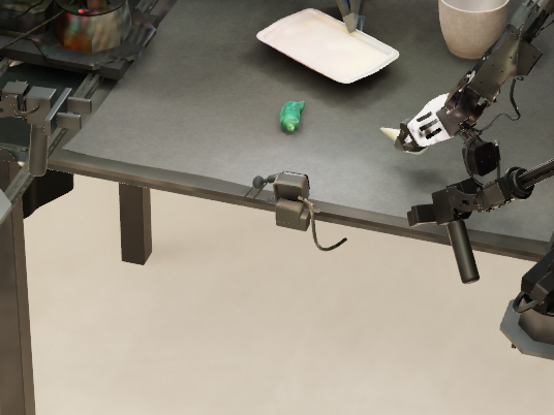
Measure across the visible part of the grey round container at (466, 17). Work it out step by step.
True span ≈ 11.5 cm
Endpoints: (439, 17), (506, 17)
Span in the image = 506 - 439 = 67 px
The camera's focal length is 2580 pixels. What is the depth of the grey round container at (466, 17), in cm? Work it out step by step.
Distance = focal length · true span / span in the image = 2580 · 11.5 / 67 = 442.8 cm
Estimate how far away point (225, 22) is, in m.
4.57
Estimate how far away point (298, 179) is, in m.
4.08
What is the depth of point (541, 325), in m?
3.77
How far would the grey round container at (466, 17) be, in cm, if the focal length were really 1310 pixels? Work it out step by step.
Distance = focal length · true span / span in the image = 1310 · 11.5 / 67 = 224.9 cm
